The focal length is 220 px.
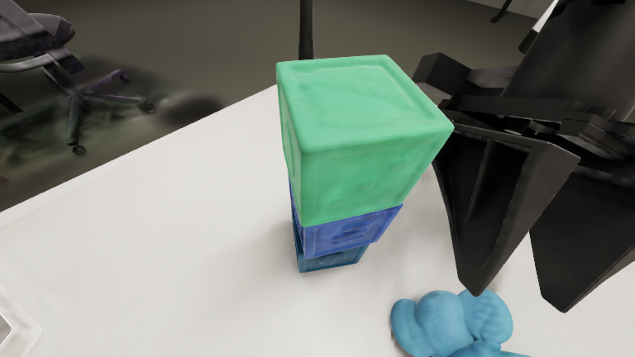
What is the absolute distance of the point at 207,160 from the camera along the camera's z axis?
0.265 meters

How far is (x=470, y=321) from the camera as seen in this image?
0.145 meters

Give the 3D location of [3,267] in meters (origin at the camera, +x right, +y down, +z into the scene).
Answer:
(-0.262, 0.074, 0.183)

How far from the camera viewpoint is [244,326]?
0.168m

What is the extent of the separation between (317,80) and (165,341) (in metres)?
0.206

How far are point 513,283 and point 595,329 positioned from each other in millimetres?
62

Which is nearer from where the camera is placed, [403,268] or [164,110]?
[403,268]

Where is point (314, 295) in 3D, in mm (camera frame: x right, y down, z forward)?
(-2, 98, 184)

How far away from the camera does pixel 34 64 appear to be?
38.23 inches

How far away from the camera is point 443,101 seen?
16.5 centimetres

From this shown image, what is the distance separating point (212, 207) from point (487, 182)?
0.229 metres

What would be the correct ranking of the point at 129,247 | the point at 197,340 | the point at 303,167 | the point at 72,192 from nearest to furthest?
1. the point at 303,167
2. the point at 197,340
3. the point at 129,247
4. the point at 72,192

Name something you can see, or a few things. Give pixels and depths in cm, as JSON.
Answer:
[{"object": "green block", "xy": [344, 162], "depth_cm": 7.4}, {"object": "blue block", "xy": [340, 234], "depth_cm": 12.9}, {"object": "chair", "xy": [16, 35], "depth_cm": 90.0}]

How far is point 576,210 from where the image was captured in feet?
0.457

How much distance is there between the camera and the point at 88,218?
0.212 m

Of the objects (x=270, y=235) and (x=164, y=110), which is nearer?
(x=270, y=235)

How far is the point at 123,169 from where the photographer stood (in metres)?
0.249

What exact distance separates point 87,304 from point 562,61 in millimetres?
350
